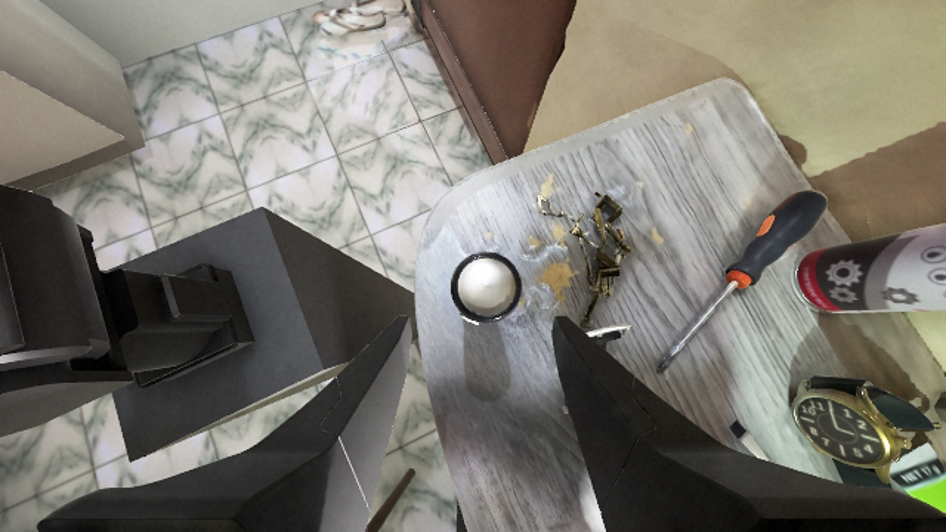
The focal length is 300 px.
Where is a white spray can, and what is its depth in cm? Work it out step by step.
Pixel: (862, 268)
Endpoints: (869, 239), (871, 311)
Size in pixels = √((871 − 869)² + (311 − 239)²) = 72 px
Real size ≈ 4.9 cm
Depth = focal length × real size ÷ size in pixels = 300 × 4.9 ÷ 72 = 20.4 cm
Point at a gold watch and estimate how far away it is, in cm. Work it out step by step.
Pixel: (868, 444)
Endpoints: (832, 459), (882, 388)
Size in pixels = √((882 − 832)² + (459 − 388)²) = 87 px
Real size ≈ 5.6 cm
Depth = focal length × real size ÷ size in pixels = 300 × 5.6 ÷ 87 = 19.3 cm
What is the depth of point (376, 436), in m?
0.08
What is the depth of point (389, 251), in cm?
114.8
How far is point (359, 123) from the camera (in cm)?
124.5
